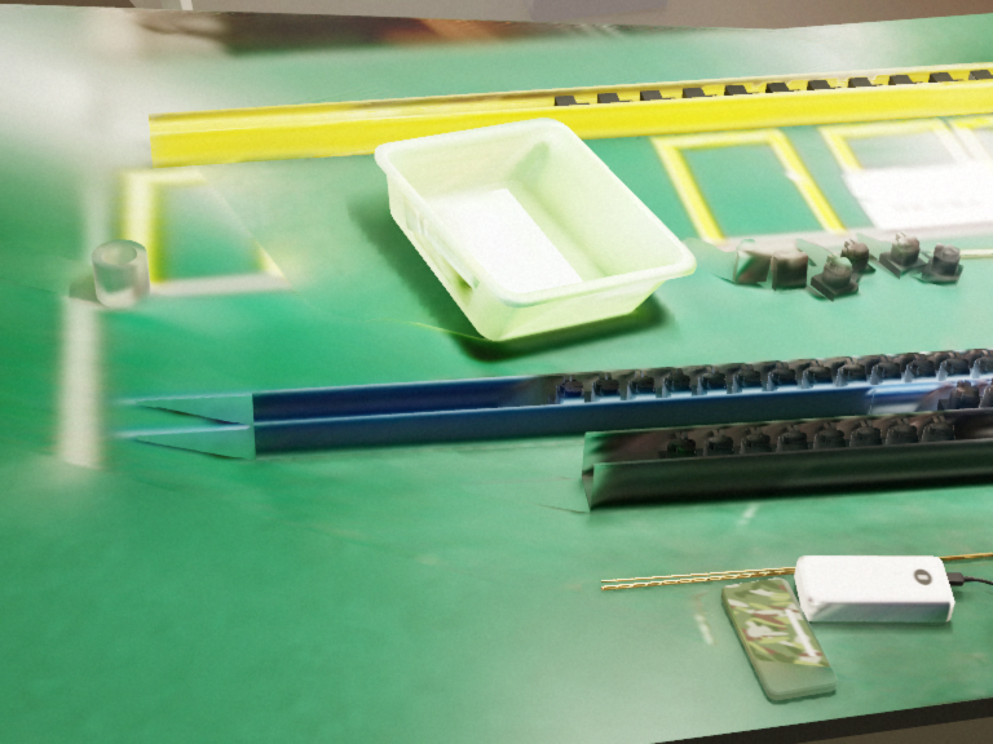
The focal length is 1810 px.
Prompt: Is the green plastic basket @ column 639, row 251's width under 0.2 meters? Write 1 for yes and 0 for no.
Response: 0

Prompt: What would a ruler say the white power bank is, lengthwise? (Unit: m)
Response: 0.16 meters

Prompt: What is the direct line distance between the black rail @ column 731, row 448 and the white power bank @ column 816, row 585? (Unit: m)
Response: 0.19 meters

